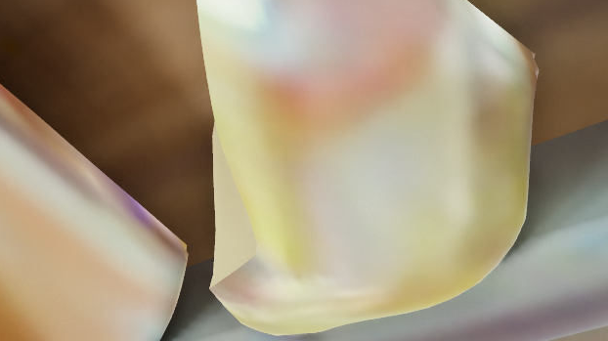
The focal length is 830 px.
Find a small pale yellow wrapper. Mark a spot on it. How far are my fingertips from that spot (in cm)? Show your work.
Where the fingertips would meet: at (339, 252), depth ~ 7.0 cm
Small pale yellow wrapper: at (362, 87), depth ~ 9.7 cm
Ahead = object depth - fingertip depth = 9.7 - 7.0 = 2.7 cm
Right of the fingertips ~ 0.2 cm
Down from the fingertips ~ -1.8 cm
Distance = sqrt(ahead**2 + right**2 + down**2) = sqrt(2.7**2 + 0.2**2 + (-1.8)**2) = 3.3 cm
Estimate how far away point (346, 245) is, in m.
0.114
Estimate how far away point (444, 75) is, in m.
0.101
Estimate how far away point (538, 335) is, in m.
0.145
